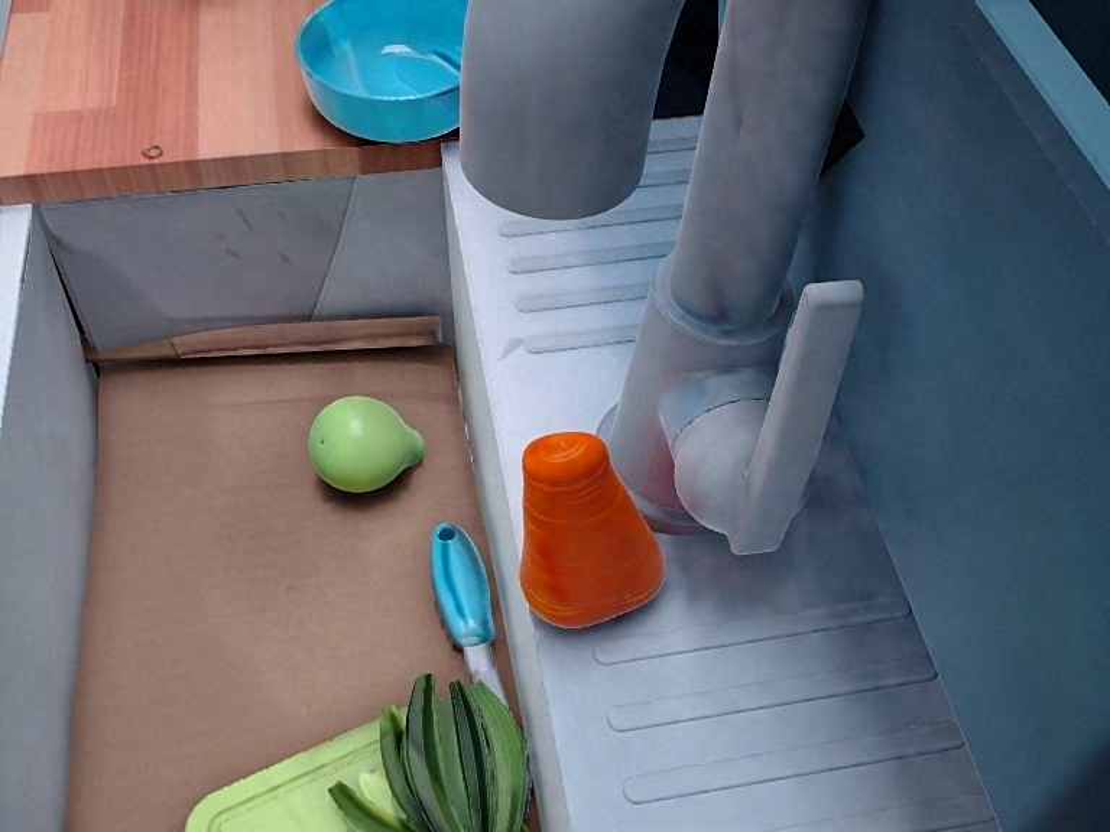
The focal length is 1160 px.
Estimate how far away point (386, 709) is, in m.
0.378
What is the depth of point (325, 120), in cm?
43.1
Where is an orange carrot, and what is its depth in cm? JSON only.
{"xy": [596, 552], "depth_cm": 27.4}
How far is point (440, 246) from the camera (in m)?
0.470
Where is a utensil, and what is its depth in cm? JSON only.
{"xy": [470, 626], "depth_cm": 39.7}
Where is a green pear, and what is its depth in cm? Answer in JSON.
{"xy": [351, 438], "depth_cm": 43.0}
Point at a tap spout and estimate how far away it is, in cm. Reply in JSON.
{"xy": [804, 59], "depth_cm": 21.2}
